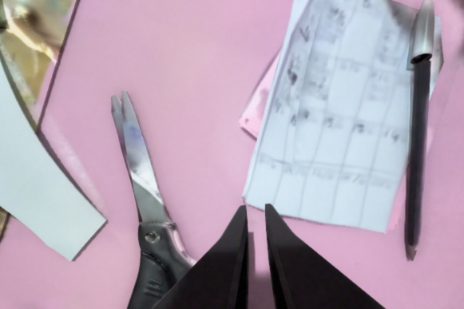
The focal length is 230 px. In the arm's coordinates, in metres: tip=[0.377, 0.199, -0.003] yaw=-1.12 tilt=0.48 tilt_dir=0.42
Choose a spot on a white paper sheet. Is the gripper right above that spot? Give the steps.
White paper sheet: at (45, 203)
Spot straight below the gripper: (254, 196)
Error right in the image ≈ -0.136 m
Error up in the image ≈ 0.005 m (measured parallel to the ground, though from here the point appears below the landing spot)
Image right, in the arm's axes = (cos(yaw), sin(yaw)) = (cos(-1.12), sin(-1.12)) = (0.436, -0.900)
Image up, in the arm's axes = (-sin(yaw), cos(yaw)) = (0.900, 0.436)
Move = error right × image right + error up × image up = -0.136 × (0.436, -0.900) + 0.005 × (0.900, 0.436) = (-0.055, 0.125) m
New position = tip + move = (0.377, 0.199) + (-0.055, 0.125) = (0.322, 0.324) m
Distance to move = √((-0.055)² + 0.125²) = 0.137 m
Lined up (within 0.02 m)? 0.137 ≥ 0.02, so no
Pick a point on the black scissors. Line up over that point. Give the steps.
Black scissors: at (161, 235)
Spot straight below the gripper: (254, 196)
Error right in the image ≈ -0.063 m
Error up in the image ≈ -0.022 m
Image right, in the arm's axes = (cos(yaw), sin(yaw)) = (cos(-1.12), sin(-1.12)) = (0.436, -0.900)
Image up, in the arm's axes = (-sin(yaw), cos(yaw)) = (0.900, 0.436)
Move = error right × image right + error up × image up = -0.063 × (0.436, -0.900) + (-0.022) × (0.900, 0.436) = (-0.047, 0.047) m
New position = tip + move = (0.377, 0.199) + (-0.047, 0.047) = (0.330, 0.246) m
Distance to move = √((-0.047)² + 0.047²) = 0.066 m
Already lined up (within 0.02 m)? 0.066 ≥ 0.02, so no
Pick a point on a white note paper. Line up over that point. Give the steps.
White note paper: at (347, 46)
Spot straight below the gripper: (254, 196)
Error right in the image ≈ 0.071 m
Error up in the image ≈ 0.100 m
Image right, in the arm's axes = (cos(yaw), sin(yaw)) = (cos(-1.12), sin(-1.12)) = (0.436, -0.900)
Image up, in the arm's axes = (-sin(yaw), cos(yaw)) = (0.900, 0.436)
Move = error right × image right + error up × image up = 0.071 × (0.436, -0.900) + 0.100 × (0.900, 0.436) = (0.121, -0.020) m
New position = tip + move = (0.377, 0.199) + (0.121, -0.020) = (0.498, 0.179) m
Distance to move = √(0.121² + (-0.020)²) = 0.123 m
Already lined up (within 0.02 m)? 0.123 ≥ 0.02, so no
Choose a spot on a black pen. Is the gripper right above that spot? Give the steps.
Black pen: at (414, 236)
Spot straight below the gripper: (254, 196)
Error right in the image ≈ 0.112 m
Error up in the image ≈ -0.035 m
Image right, in the arm's axes = (cos(yaw), sin(yaw)) = (cos(-1.12), sin(-1.12)) = (0.436, -0.900)
Image up, in the arm's axes = (-sin(yaw), cos(yaw)) = (0.900, 0.436)
Move = error right × image right + error up × image up = 0.112 × (0.436, -0.900) + (-0.035) × (0.900, 0.436) = (0.017, -0.116) m
New position = tip + move = (0.377, 0.199) + (0.017, -0.116) = (0.394, 0.083) m
Distance to move = √(0.017² + (-0.116)²) = 0.117 m
Lined up (within 0.02 m)? 0.117 ≥ 0.02, so no
